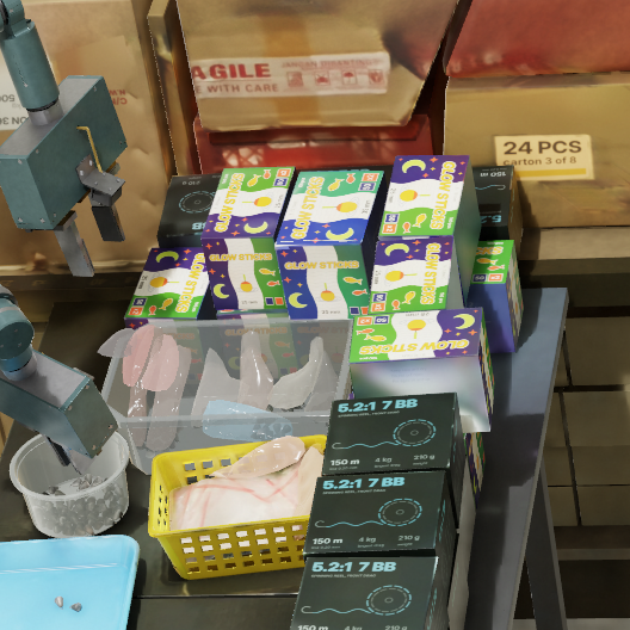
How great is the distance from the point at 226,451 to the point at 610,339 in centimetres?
57.2

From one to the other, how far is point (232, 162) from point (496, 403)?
45.3cm

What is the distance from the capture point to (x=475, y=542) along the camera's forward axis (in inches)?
139.37

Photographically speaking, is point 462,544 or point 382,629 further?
point 462,544

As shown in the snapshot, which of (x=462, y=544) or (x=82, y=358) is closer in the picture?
(x=462, y=544)

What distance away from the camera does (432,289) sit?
3.58 metres

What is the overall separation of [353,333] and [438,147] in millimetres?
466

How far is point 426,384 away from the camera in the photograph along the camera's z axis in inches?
137.94

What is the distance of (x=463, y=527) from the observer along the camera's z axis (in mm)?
3488

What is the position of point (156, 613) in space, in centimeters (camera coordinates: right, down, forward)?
(-15.2, 28.8, 352.3)

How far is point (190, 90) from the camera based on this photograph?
3.96 meters

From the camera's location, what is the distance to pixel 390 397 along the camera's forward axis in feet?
11.48

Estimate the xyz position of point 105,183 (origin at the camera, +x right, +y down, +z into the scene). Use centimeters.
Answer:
(-20.6, -12.9, 359.1)

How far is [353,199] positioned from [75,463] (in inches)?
15.81

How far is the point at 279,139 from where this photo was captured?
394.2cm

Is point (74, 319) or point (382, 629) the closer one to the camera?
point (382, 629)

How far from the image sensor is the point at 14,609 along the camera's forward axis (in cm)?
355.6
